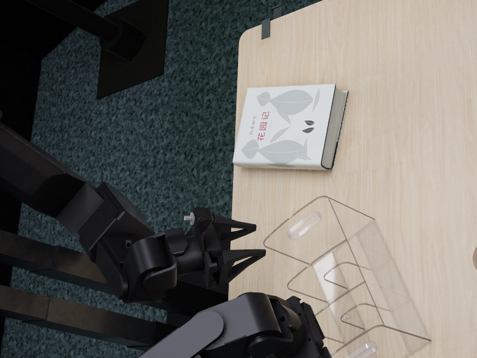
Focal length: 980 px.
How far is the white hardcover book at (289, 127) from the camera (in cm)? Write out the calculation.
Physical size ≈ 15.4 cm
Edges: (289, 168), (291, 85)
Size in the image = √((291 - 289)² + (168 - 85)²) = 83 px
Distance = focal length · physical size / size in the image = 980 · 15.4 / 83 = 181.8 cm
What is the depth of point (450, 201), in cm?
153.8
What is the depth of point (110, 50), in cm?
322.5
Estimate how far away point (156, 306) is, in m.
2.053
